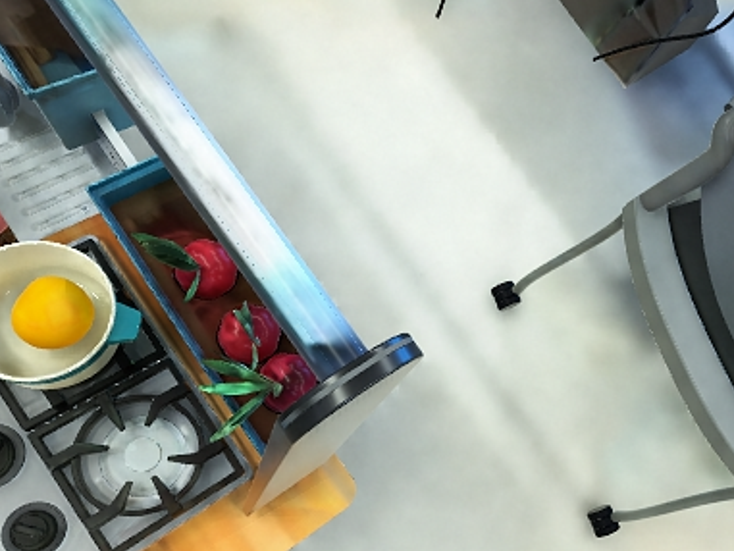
Please tell me whether the point at (655, 133) or the point at (54, 515) is farther from the camera. Answer: The point at (655, 133) is further away.
Depth-wise, the point at (299, 193) or the point at (66, 166): which comes first? Answer: Pretty sure it's the point at (66, 166).
At what distance from the camera does the point at (713, 517) appear? I need it in m. Answer: 1.3 meters, roughly.
camera to the point at (209, 118) distance pls
I need it in m. Answer: Roughly 1.5 meters.
What depth does the camera see the point at (694, 316) at? I need it in m. Answer: That's 0.9 meters.
Distance between the point at (713, 517) and the point at (66, 166) please
I need it in m. Answer: Estimated: 1.3 meters.
